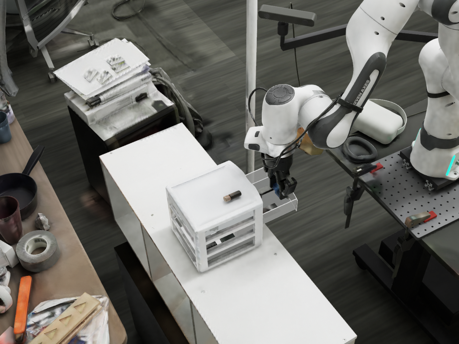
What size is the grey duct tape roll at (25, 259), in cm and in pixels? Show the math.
Actual span ~ 11.2 cm
Edges: (19, 259), (57, 241)
Span in pixels = sqrt((57 - 19)**2 + (259 - 241)**2) = 42 px
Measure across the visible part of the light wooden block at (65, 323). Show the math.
Actual span ~ 6.7 cm
Edges: (58, 316), (75, 335)
Span in pixels = sqrt((75 - 58)**2 + (335 - 316)**2) = 25 px
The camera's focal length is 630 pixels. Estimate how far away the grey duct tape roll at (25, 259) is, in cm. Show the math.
Distance from the camera = focal length * actual span / span in pixels = 630 * 11.2 / 42 = 168.0 cm
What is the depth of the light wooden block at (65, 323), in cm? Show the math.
Distance from the camera = focal length * actual span / span in pixels = 630 * 6.7 / 25 = 168.8 cm
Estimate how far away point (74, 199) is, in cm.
298.0
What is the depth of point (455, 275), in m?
1.720
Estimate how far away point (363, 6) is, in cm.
141.8
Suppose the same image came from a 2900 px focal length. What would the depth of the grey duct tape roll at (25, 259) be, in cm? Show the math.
Distance from the camera = focal length * actual span / span in pixels = 2900 * 11.2 / 42 = 773.3 cm
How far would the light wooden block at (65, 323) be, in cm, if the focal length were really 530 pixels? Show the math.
Distance from the camera = focal length * actual span / span in pixels = 530 * 6.7 / 25 = 142.0 cm
